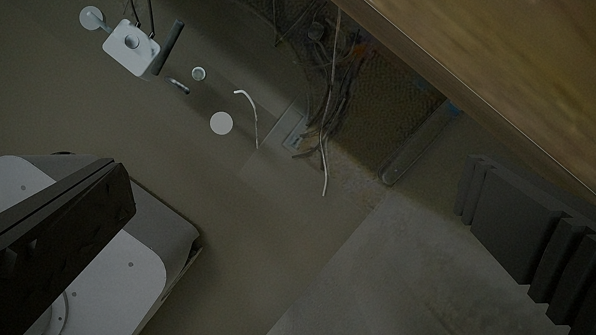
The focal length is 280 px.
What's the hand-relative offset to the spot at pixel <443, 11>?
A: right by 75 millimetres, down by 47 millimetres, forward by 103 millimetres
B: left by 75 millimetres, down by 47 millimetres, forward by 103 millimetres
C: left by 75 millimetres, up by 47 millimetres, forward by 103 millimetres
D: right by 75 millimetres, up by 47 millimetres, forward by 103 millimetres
D
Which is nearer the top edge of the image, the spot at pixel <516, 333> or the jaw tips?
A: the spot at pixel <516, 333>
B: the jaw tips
B
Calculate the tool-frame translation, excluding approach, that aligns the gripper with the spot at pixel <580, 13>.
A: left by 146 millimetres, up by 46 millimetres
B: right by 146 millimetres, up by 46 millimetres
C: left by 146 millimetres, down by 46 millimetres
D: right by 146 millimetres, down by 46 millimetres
B
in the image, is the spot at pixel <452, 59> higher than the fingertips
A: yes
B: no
A
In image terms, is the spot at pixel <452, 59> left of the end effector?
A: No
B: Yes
A
